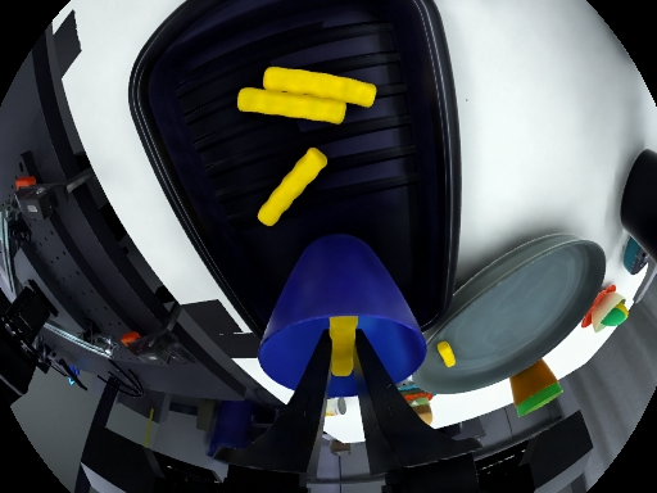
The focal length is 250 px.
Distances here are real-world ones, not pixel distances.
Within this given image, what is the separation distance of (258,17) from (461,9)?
0.107m

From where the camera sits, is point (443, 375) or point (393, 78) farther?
point (443, 375)

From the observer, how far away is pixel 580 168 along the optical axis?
0.120 meters

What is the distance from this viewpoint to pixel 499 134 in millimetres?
116

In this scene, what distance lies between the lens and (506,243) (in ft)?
0.537

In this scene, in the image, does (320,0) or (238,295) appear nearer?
(320,0)

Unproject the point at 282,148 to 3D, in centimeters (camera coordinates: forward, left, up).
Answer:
(12.3, 2.4, 5.3)

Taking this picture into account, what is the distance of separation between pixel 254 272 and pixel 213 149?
9.2 centimetres

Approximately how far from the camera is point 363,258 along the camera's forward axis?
12.2 cm

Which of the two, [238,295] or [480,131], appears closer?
[480,131]

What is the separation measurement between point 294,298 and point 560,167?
0.692 feet

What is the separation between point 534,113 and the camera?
0.342 feet

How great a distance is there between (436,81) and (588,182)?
7.59 inches

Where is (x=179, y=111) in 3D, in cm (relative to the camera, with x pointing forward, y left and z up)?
(10.6, 8.4, 7.6)

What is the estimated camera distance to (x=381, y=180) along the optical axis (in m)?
0.135

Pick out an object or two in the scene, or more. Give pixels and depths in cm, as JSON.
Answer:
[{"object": "orange cup", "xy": [537, 378], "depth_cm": 21.9}, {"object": "yellow fry", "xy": [266, 100], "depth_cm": 9.8}]

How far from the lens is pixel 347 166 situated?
13.0 centimetres

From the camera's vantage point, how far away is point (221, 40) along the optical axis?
0.277ft
